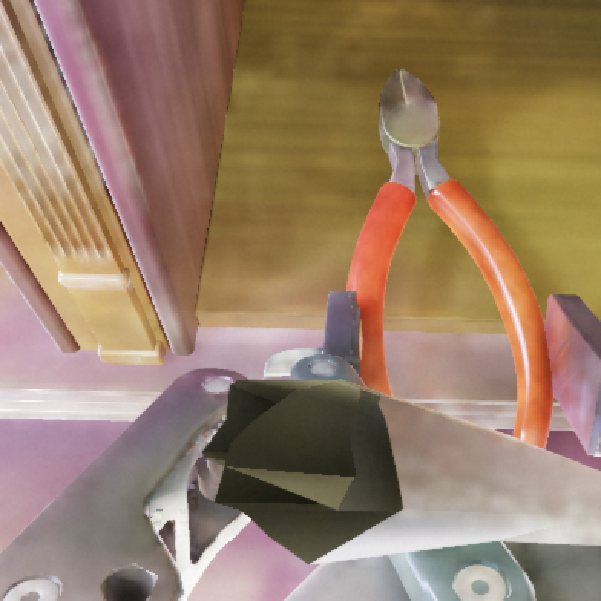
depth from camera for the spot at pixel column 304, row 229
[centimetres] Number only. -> 23.6
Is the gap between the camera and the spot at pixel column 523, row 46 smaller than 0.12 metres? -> No.
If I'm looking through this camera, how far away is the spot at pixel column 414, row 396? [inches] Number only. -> 8.3
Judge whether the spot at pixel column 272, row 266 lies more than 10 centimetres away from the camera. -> Yes.
